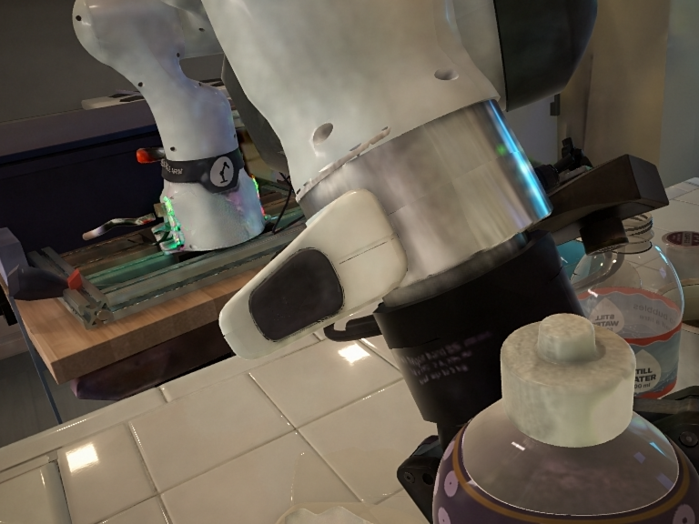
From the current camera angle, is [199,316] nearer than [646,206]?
No

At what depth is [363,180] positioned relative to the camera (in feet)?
0.659

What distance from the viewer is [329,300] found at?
8.05 inches

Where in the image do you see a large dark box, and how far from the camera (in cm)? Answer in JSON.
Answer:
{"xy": [35, 131], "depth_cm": 121.9}

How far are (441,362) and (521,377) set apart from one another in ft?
0.271

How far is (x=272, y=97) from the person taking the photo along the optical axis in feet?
0.714

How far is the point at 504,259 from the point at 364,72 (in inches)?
3.11

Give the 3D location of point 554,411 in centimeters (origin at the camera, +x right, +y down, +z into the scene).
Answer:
(4.3, 3.2, 12.7)

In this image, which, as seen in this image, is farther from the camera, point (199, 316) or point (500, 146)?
point (199, 316)

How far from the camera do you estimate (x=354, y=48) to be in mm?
198

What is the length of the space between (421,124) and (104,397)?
78.3 cm

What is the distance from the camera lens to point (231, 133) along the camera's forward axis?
37.65 inches

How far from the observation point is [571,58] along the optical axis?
0.289 metres

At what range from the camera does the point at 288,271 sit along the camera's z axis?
20.5 centimetres

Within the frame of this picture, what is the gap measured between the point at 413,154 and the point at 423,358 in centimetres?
7.2

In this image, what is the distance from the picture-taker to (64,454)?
0.523 meters

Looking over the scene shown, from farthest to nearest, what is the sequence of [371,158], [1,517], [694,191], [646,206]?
[694,191]
[1,517]
[646,206]
[371,158]

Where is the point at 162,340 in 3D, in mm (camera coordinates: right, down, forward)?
(-258, 109, 878)
